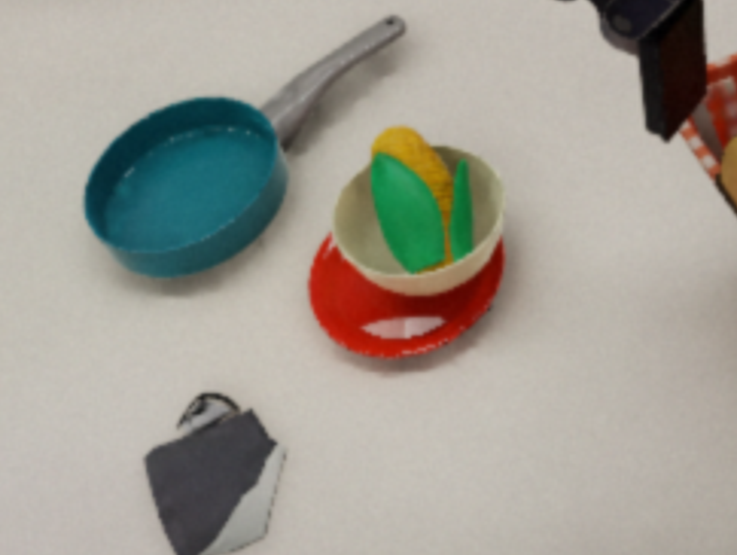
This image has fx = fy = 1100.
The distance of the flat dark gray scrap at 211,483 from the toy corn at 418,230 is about 15 centimetres.
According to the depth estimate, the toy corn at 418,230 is 49 centimetres from the camera.
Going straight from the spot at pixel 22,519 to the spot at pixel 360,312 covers 19 centimetres.
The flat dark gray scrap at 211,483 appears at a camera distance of 50 centimetres.
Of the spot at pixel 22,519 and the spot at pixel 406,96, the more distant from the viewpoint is the spot at pixel 406,96.
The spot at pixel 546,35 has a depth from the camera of 61 centimetres.
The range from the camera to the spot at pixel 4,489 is 54 centimetres.
